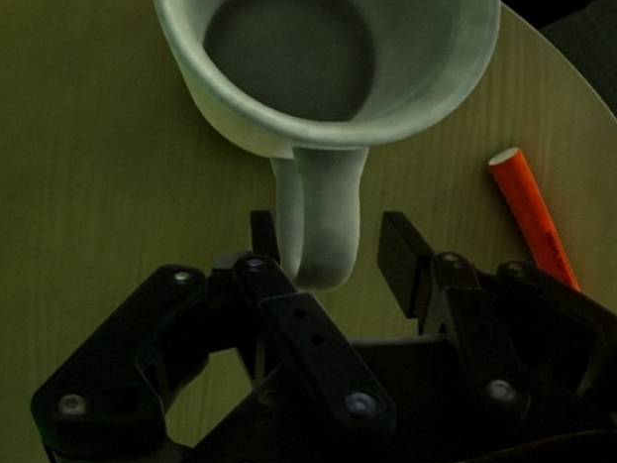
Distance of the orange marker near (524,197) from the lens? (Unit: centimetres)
The depth is 22.4 cm.

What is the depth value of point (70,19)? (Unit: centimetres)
Close to 19.7 cm.

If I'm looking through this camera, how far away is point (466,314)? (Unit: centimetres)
10.0 cm, roughly.

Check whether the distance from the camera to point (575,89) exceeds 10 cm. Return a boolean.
True

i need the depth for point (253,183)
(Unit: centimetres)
Roughly 21.9 cm from the viewpoint.

